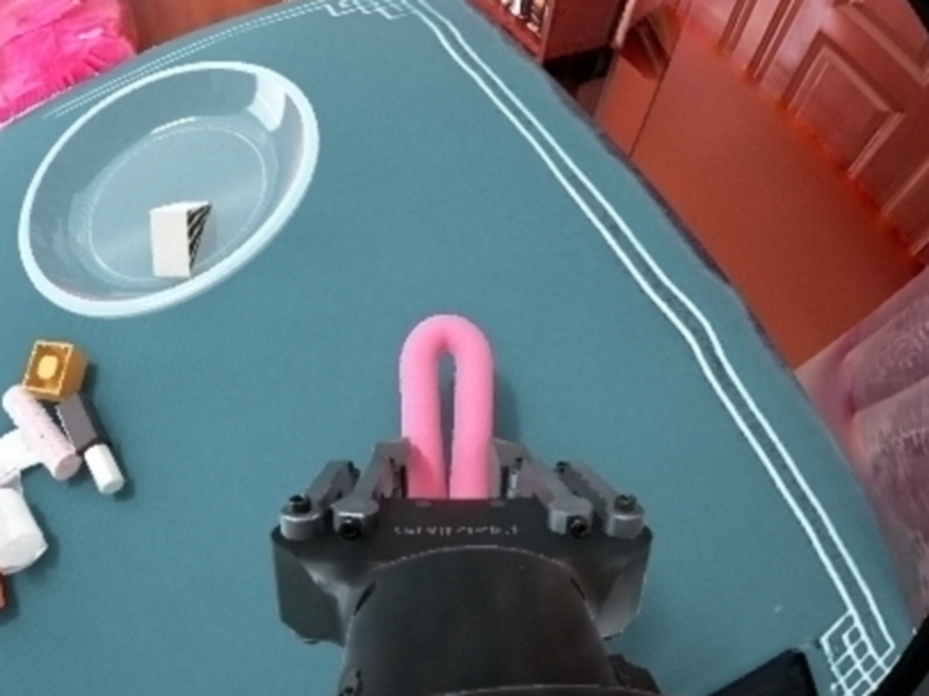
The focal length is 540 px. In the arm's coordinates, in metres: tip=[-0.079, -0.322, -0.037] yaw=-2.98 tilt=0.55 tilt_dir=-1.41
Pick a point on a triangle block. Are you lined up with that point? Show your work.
Triangle block: at (172, 224)
Spot straight below the gripper: (443, 460)
Error right in the image ~ -0.172 m
Error up in the image ~ 0.132 m
Image right, in the arm's axes = (cos(yaw), sin(yaw)) = (cos(-2.98), sin(-2.98)) = (-0.987, -0.161)
Image up, in the arm's axes = (-sin(yaw), cos(yaw)) = (0.161, -0.987)
Move = error right * image right + error up * image up = -0.172 * (-0.987, -0.161) + 0.132 * (0.161, -0.987) = (0.191, -0.103) m
New position = tip + move = (-0.079, -0.322) + (0.191, -0.103) = (0.112, -0.425) m
Length of the move = sqrt(0.191**2 + (-0.103)**2) = 0.217 m
Lined up (within 0.02 m)? 0.217 >= 0.02, so no
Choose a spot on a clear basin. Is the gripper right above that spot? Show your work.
Clear basin: at (199, 144)
Spot straight below the gripper: (443, 460)
Error right in the image ~ -0.188 m
Error up in the image ~ 0.230 m
Image right, in the arm's axes = (cos(yaw), sin(yaw)) = (cos(-2.98), sin(-2.98)) = (-0.987, -0.161)
Image up, in the arm's axes = (-sin(yaw), cos(yaw)) = (0.161, -0.987)
Move = error right * image right + error up * image up = -0.188 * (-0.987, -0.161) + 0.230 * (0.161, -0.987) = (0.223, -0.197) m
New position = tip + move = (-0.079, -0.322) + (0.223, -0.197) = (0.144, -0.519) m
Length of the move = sqrt(0.223**2 + (-0.197)**2) = 0.298 m
Lined up (within 0.02 m)? 0.298 >= 0.02, so no
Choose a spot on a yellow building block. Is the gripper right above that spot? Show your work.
Yellow building block: at (58, 368)
Spot straight below the gripper: (443, 460)
Error right in the image ~ -0.232 m
Error up in the image ~ 0.034 m
Image right, in the arm's axes = (cos(yaw), sin(yaw)) = (cos(-2.98), sin(-2.98)) = (-0.987, -0.161)
Image up, in the arm's axes = (-sin(yaw), cos(yaw)) = (0.161, -0.987)
Move = error right * image right + error up * image up = -0.232 * (-0.987, -0.161) + 0.034 * (0.161, -0.987) = (0.234, 0.004) m
New position = tip + move = (-0.079, -0.322) + (0.234, 0.004) = (0.155, -0.318) m
Length of the move = sqrt(0.234**2 + 0.004**2) = 0.234 m
Lined up (within 0.02 m)? 0.234 >= 0.02, so no
